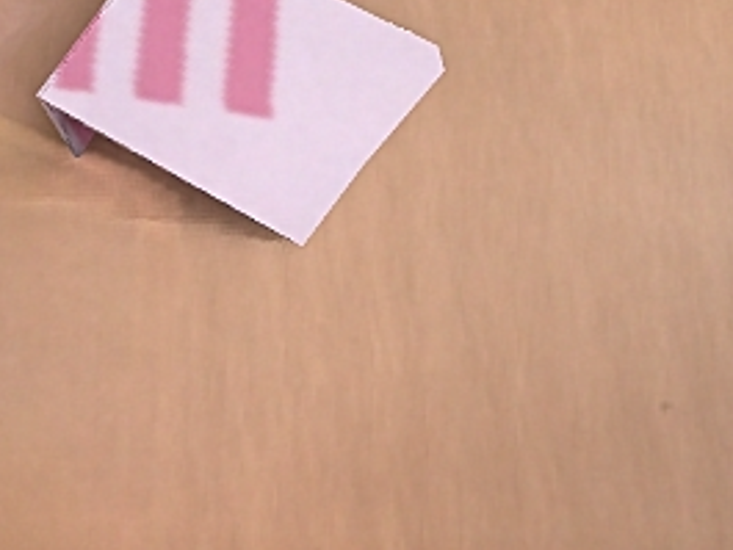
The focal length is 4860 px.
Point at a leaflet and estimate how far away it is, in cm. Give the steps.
Location: (280, 84)
Edge pixels: (91, 21), (370, 155)
Size in pixels = sqrt((370 - 91)^2 + (155 - 21)^2) = 310 px
Real size: about 8.9 cm
Depth = focal length * real size / size in pixels = 4860 * 8.9 / 310 = 139.5 cm
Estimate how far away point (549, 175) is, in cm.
133.8
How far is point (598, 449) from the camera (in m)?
1.257
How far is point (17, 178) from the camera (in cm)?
134.4
